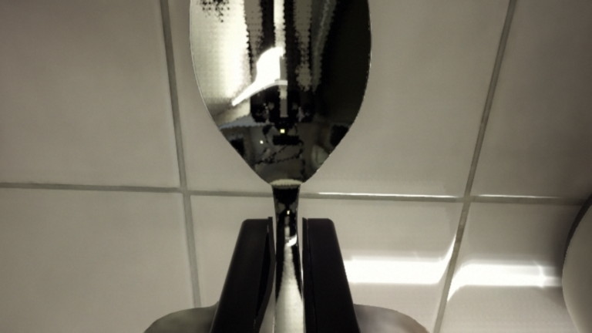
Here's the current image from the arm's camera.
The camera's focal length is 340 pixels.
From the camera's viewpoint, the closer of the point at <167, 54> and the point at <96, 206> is the point at <167, 54>.
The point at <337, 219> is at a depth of 5.3in.
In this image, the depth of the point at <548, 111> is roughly 4.6in.
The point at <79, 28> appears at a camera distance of 4.3in.
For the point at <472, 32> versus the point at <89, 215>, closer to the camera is the point at <472, 32>.
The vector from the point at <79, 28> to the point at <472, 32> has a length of 5.0in.
